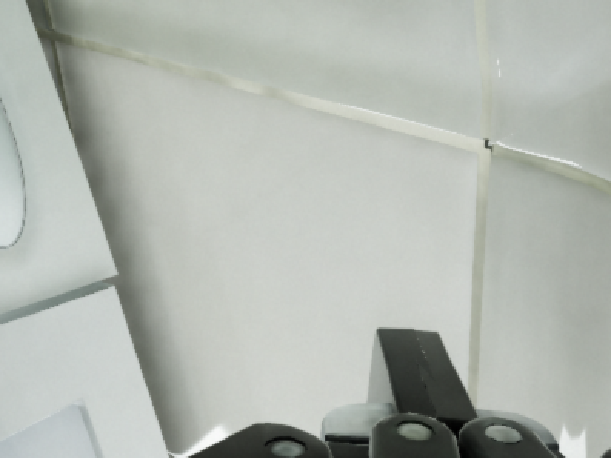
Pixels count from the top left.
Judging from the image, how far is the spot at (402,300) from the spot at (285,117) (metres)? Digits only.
0.052
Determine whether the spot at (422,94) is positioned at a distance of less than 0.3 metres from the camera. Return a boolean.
true
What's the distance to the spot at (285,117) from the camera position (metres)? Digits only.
0.222
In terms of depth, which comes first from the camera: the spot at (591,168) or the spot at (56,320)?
spot at (591,168)
